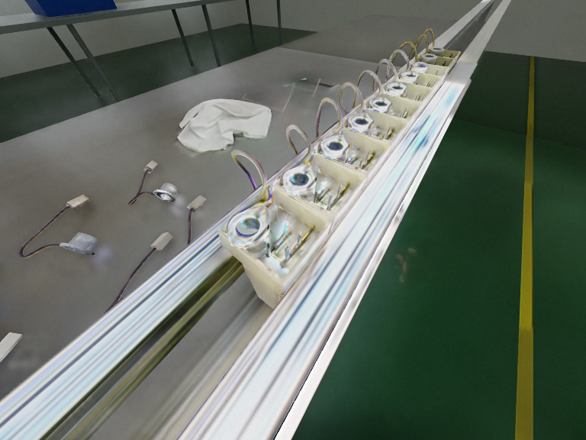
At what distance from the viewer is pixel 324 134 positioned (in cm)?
21.4

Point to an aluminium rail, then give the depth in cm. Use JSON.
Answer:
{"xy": [290, 329], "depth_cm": 10.0}

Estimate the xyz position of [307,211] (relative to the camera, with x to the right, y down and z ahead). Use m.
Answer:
(0.010, -0.006, 0.130)

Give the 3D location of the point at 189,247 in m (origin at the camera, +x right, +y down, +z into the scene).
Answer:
(-0.068, 0.018, 0.131)

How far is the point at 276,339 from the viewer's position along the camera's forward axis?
97mm

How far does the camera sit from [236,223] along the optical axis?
11.3 centimetres

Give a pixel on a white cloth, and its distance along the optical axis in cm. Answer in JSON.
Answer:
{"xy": [239, 118], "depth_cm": 46.2}

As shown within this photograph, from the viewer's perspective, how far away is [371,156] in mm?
184

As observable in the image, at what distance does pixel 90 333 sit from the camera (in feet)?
0.331

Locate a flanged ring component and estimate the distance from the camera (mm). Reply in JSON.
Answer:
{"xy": [255, 234], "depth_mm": 108}

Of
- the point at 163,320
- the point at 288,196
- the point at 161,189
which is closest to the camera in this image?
the point at 163,320

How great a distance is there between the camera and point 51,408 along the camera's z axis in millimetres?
84

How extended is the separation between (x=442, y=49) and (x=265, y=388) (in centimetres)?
50.4

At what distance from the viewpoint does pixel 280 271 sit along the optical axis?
11.7 cm

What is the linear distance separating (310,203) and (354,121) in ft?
0.347

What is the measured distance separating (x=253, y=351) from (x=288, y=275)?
0.039m

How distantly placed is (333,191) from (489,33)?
2.296 ft

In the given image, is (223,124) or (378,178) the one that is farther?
(223,124)

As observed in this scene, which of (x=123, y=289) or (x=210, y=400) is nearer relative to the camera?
(x=210, y=400)

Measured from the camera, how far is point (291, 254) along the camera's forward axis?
123 mm
